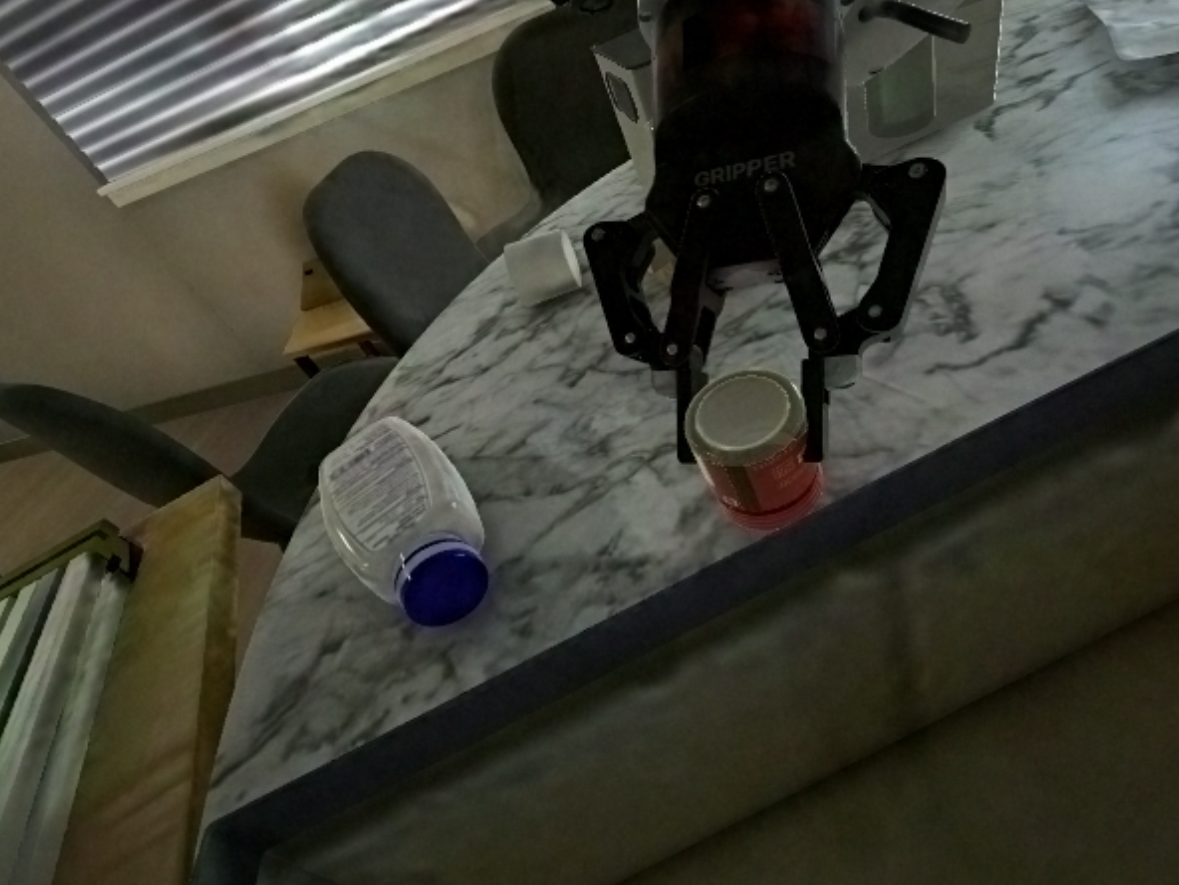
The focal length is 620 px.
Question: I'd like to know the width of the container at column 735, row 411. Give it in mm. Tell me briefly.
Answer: About 41 millimetres, judging by the image.

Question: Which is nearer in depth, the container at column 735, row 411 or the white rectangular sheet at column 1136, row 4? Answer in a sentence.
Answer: The container is closer.

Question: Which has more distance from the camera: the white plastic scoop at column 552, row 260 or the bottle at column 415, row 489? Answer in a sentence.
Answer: I'd go with the white plastic scoop.

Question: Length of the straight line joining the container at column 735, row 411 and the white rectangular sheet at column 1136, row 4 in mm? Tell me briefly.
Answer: Straight line: 546 millimetres.

